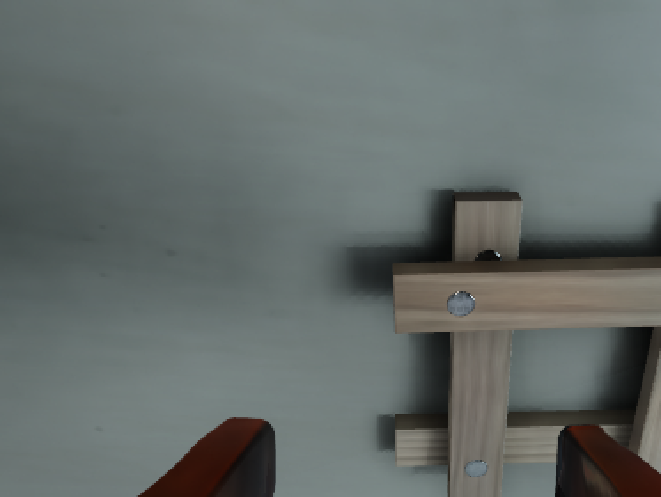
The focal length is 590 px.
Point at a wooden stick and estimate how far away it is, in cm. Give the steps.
Position in the image: (472, 426)
Endpoints: (448, 418), (506, 420)
Span in pixels = sqrt((506 - 448)**2 + (420 - 418)**2) = 58 px
Real span ~ 1.8 cm
Distance from the camera = focal length * real span / span in pixels = 590 * 1.8 / 58 = 18.3 cm
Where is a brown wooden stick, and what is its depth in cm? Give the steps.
Position in the image: (610, 284)
Endpoints: (602, 257), (604, 326)
Span in pixels = sqrt((604 - 602)**2 + (326 - 257)**2) = 69 px
Real span ~ 1.9 cm
Distance from the camera = focal length * real span / span in pixels = 590 * 1.9 / 69 = 16.2 cm
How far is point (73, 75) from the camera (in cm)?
13.9
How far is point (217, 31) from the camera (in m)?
0.135
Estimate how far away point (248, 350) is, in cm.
18.4
